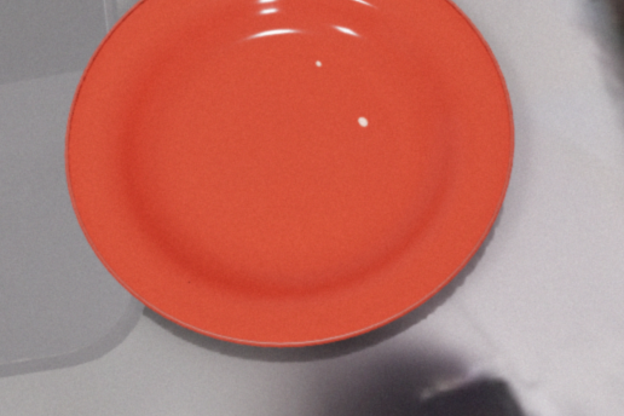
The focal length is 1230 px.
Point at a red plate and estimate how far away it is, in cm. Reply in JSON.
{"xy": [321, 214], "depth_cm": 52.4}
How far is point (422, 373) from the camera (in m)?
0.504
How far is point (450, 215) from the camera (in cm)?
50.3
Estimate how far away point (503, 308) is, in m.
0.509
